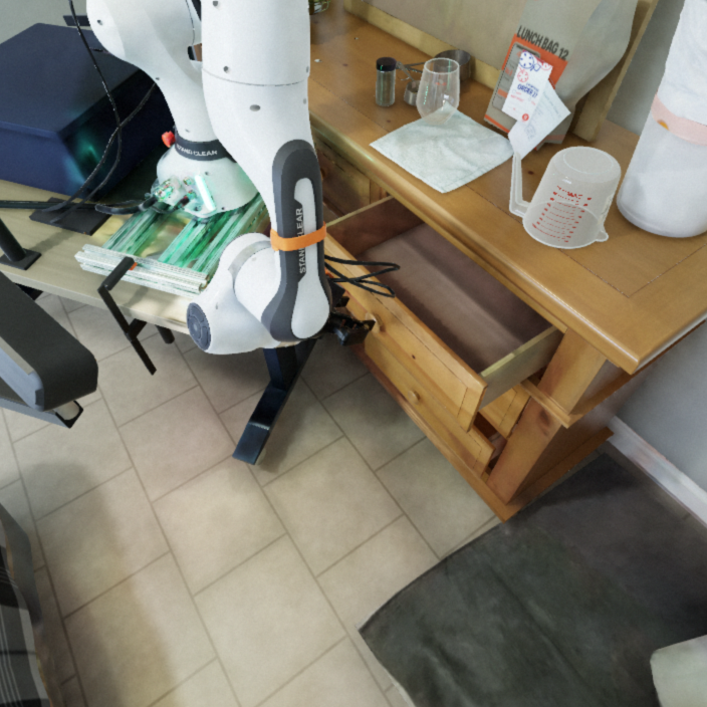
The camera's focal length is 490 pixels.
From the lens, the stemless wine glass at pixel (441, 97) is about 979 mm away.
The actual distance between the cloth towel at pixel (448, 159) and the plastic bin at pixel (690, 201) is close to 422 mm.
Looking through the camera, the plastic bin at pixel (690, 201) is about 761 mm away.
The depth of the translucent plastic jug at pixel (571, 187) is 741 mm.
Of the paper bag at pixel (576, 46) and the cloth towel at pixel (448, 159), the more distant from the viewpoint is the cloth towel.
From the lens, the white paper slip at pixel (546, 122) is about 917 mm away.
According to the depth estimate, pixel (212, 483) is 1494 mm from the camera.
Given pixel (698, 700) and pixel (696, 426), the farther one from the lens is pixel (696, 426).
